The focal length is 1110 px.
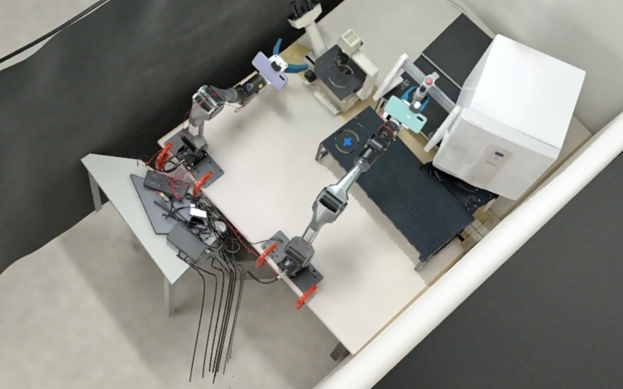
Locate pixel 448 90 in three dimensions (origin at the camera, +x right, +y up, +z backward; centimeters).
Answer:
(52.6, 40.0, -425.8)

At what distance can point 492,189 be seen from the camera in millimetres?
4064

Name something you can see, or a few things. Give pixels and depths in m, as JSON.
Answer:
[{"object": "black low table", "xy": [419, 211], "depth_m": 4.077}, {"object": "beige microscope", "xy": [323, 91], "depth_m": 4.342}, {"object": "white incubator", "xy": [520, 80], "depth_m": 3.777}, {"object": "grey power supply", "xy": [181, 243], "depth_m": 4.126}]

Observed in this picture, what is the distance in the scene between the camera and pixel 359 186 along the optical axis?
4080mm

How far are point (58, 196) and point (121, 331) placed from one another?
67.7 cm

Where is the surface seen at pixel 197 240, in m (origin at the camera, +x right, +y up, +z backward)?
(-0.424, -0.172, -4.136)

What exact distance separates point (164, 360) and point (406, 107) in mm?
1630

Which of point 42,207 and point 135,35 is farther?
point 42,207

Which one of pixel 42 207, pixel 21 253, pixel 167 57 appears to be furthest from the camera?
pixel 21 253

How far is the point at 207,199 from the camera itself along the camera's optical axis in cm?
419.8

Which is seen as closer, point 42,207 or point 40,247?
point 42,207

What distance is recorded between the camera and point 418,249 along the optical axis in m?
4.03

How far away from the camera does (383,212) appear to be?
159.75 inches

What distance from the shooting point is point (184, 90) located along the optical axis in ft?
14.32

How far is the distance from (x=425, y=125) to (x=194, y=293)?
1308 mm

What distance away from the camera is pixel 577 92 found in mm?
3796

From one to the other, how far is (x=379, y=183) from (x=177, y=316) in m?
1.20

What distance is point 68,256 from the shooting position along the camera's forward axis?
478.3cm
